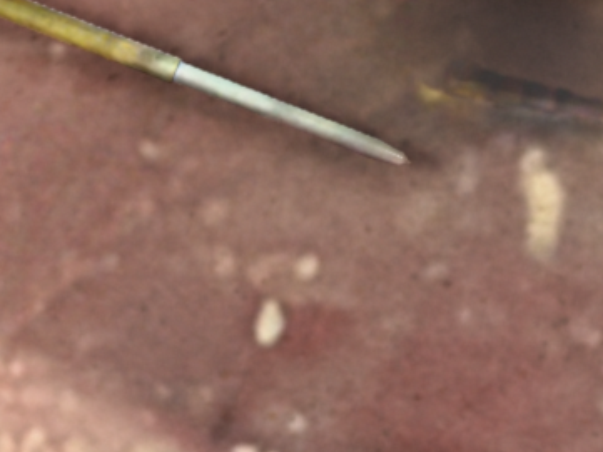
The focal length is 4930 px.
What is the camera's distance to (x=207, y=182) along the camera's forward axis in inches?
38.55

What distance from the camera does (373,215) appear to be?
0.979 meters

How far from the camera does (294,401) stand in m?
0.964

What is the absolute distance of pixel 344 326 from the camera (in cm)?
97.0

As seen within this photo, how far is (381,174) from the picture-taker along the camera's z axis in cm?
98.2

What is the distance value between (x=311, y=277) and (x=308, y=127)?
0.098 feet

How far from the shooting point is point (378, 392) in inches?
38.03

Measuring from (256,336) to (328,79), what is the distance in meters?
0.057

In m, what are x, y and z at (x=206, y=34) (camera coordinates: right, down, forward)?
(-0.019, -0.039, 0.990)

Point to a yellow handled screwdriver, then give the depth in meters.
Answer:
(171, 64), 0.976 meters

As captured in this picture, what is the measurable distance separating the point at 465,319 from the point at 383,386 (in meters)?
0.022

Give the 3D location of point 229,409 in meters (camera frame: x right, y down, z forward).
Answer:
(-0.014, 0.036, 0.963)

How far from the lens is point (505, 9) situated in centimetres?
99.5

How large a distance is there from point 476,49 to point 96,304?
3.71 inches

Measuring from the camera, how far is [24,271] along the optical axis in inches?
38.22
